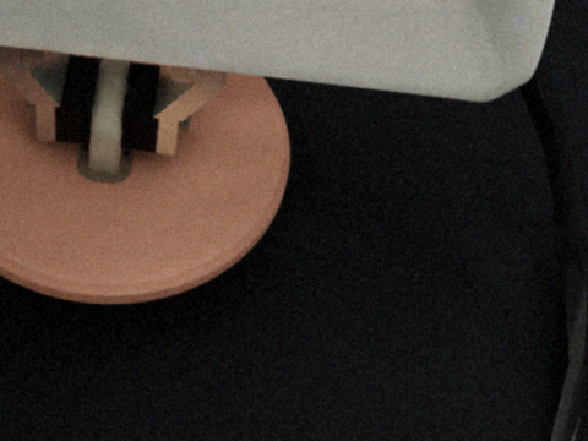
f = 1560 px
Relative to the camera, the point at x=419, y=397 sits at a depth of 42 cm.
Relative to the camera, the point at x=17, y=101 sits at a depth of 42 cm.
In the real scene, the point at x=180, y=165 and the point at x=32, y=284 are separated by 5 cm, point to point.
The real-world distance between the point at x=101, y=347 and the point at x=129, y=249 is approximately 4 cm.
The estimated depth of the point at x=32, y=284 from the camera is 39 cm.
